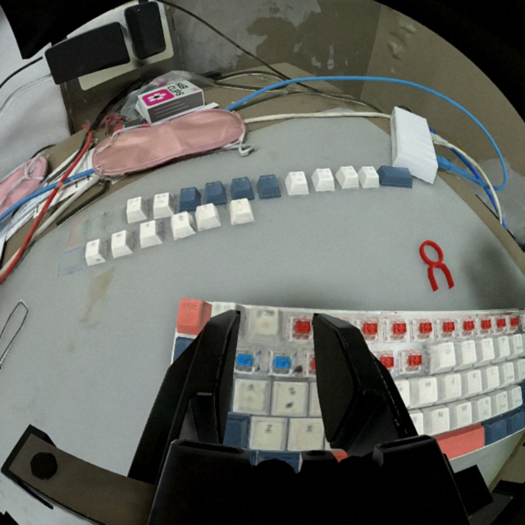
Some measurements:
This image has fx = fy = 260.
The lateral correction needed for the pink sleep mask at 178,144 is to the left.
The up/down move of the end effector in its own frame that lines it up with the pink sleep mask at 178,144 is 0.083 m up.
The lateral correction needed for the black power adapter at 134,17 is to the left.
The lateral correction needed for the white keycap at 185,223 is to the left.
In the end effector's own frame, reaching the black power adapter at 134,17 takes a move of 0.151 m to the left, 0.245 m up and 0.159 m forward.
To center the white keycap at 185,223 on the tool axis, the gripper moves 0.067 m to the left and 0.018 m up.
